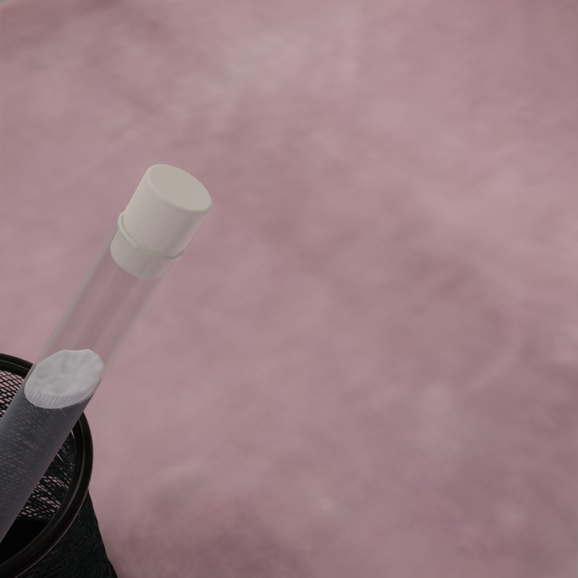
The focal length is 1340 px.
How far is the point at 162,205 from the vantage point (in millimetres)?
343

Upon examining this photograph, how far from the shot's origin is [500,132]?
624mm

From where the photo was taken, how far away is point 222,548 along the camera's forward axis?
1.576 feet

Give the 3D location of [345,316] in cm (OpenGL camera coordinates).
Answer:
(2.3, -1.1, -55.2)

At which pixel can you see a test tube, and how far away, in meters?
[55,399], 0.379 meters

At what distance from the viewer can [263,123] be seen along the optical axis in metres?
0.637

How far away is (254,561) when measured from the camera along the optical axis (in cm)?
47.6

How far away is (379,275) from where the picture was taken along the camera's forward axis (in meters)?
0.567

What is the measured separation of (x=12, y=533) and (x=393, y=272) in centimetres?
19.2

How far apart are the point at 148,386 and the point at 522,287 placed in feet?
0.526

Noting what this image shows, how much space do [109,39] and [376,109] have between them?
0.148 metres

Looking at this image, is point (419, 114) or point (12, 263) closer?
point (12, 263)

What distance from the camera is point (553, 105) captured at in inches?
25.01

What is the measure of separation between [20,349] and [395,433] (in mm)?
158

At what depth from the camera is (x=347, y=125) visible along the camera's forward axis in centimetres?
63.3

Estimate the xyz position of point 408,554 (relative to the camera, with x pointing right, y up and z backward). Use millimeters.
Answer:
(43, -94, -475)

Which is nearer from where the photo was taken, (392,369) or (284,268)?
(392,369)

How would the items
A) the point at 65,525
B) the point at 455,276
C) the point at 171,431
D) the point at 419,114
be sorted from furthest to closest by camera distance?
the point at 419,114 → the point at 455,276 → the point at 171,431 → the point at 65,525
